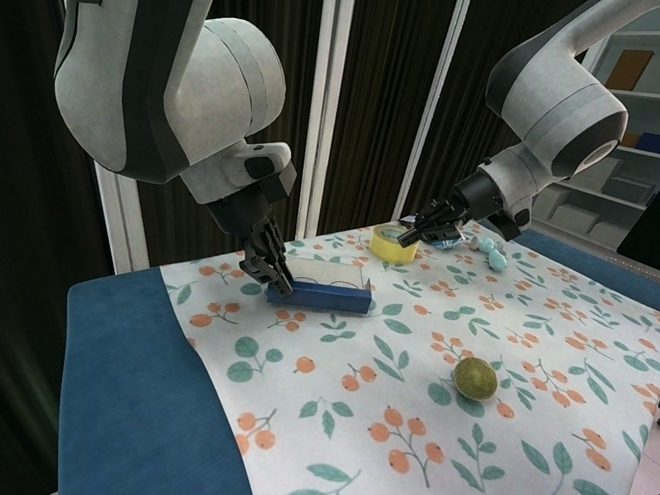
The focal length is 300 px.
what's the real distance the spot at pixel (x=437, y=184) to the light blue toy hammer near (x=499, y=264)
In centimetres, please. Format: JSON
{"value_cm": 63.9}
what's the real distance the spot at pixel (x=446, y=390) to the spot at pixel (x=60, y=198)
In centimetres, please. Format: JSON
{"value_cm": 63.9}
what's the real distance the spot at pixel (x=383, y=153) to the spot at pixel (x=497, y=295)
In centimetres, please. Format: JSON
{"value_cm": 63.3}
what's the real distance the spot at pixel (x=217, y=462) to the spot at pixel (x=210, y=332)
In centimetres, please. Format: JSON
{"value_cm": 16.7}
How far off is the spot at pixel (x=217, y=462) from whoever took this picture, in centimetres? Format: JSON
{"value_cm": 27.9}
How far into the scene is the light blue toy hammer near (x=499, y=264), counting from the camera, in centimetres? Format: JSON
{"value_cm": 67.4}
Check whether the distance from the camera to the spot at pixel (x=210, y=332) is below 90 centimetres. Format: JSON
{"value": true}
